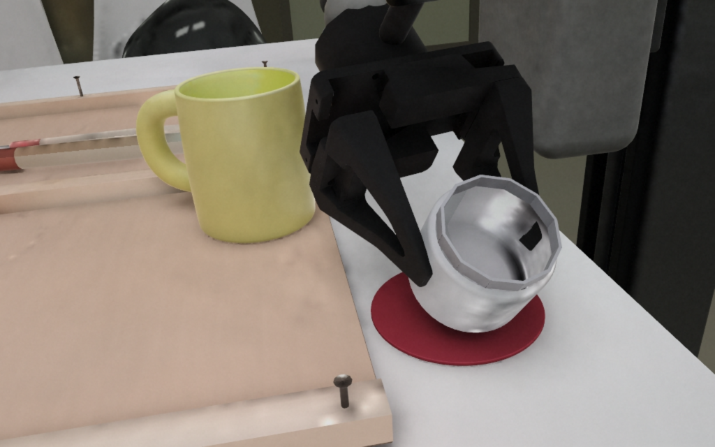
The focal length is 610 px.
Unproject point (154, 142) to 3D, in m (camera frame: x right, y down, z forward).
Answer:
(-0.138, -0.055, 0.418)

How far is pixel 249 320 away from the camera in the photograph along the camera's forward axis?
1.035 ft

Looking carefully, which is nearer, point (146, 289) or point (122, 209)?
point (146, 289)

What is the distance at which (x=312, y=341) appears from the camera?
298 millimetres

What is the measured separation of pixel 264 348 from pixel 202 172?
0.423 ft

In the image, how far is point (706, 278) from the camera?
637 millimetres

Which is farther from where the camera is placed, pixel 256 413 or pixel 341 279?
pixel 341 279

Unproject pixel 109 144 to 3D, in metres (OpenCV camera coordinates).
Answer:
(-0.213, -0.068, 0.528)

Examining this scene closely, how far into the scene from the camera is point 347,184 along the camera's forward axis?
29.9 cm

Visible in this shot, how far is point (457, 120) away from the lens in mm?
358

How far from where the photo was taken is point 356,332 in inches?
11.88

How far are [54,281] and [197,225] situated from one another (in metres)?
0.095

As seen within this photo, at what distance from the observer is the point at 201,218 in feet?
1.300

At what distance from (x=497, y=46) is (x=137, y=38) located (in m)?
1.125

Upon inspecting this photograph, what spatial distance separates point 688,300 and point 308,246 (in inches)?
18.45

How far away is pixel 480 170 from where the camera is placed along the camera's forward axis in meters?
0.335

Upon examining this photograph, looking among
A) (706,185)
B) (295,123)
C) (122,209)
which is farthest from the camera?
(706,185)
